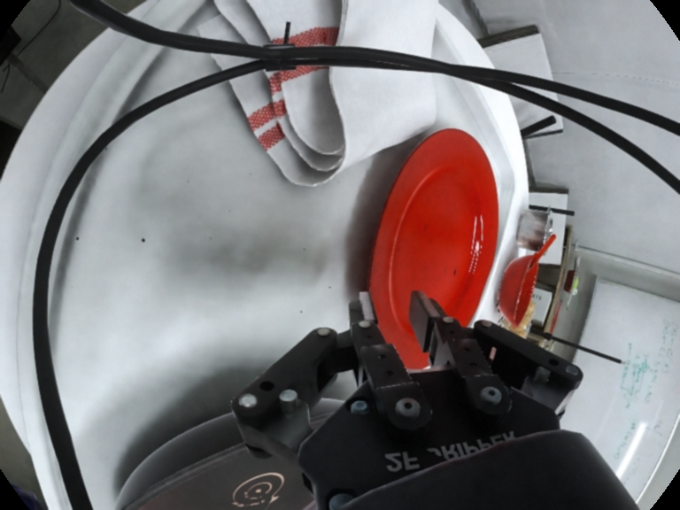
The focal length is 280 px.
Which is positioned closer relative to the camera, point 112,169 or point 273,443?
point 273,443

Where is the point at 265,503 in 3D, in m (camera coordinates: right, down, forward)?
(-0.080, 0.266, 0.204)

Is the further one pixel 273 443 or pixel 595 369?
pixel 595 369

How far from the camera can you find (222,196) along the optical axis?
0.453 feet

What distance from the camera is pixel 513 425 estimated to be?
0.199ft

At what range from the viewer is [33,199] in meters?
0.07

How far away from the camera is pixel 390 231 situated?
20.1 centimetres

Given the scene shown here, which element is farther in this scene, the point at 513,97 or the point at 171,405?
the point at 513,97

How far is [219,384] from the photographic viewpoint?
0.518ft

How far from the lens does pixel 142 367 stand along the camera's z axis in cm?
12.3

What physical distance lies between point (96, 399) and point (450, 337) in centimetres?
20.0

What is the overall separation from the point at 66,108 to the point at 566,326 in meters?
2.02

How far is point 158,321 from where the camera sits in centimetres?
12.7

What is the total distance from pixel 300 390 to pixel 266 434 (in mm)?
25

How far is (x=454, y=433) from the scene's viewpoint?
0.06m

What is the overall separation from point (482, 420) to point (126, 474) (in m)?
0.24

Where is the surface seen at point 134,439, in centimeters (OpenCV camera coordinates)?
(-13.9, 12.4, 12.0)
